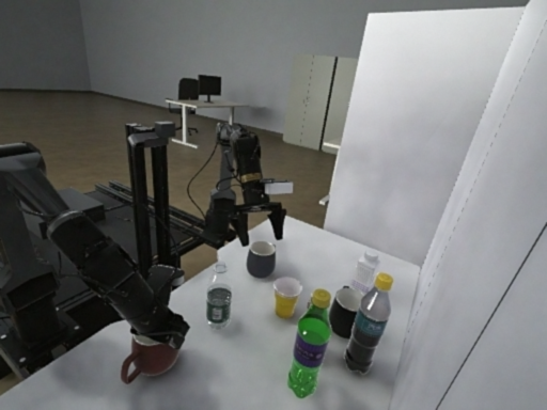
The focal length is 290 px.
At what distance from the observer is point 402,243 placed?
107.3cm

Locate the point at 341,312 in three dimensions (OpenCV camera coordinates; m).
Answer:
(0.163, 0.258, 0.687)

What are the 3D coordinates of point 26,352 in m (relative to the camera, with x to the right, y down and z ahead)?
(-0.528, 0.316, 0.609)

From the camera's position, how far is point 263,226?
118.2 cm

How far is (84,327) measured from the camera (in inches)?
39.75

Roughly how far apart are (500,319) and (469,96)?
85.2cm

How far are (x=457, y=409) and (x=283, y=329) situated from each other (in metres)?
0.53

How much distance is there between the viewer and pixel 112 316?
3.606ft

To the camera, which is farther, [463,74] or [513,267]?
[463,74]

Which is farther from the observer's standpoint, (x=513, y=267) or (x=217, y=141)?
(x=217, y=141)

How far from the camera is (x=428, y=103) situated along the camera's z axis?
90.8cm

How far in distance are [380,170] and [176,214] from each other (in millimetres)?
887

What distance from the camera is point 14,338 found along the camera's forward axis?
2.083 ft

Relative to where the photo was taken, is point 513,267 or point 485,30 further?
point 485,30

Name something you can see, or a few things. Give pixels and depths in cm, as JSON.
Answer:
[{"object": "dark grey mug", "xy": [258, 269], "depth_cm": 85.3}, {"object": "cola bottle", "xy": [361, 355], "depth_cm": 59.7}, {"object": "yellow cup", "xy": [291, 287], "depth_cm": 76.5}, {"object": "green soda bottle", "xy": [311, 334], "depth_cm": 48.9}, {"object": "clear water bottle", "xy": [220, 284], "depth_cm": 63.3}]

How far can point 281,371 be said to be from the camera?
0.61 m

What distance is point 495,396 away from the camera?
171mm

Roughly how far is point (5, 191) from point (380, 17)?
109.6 cm
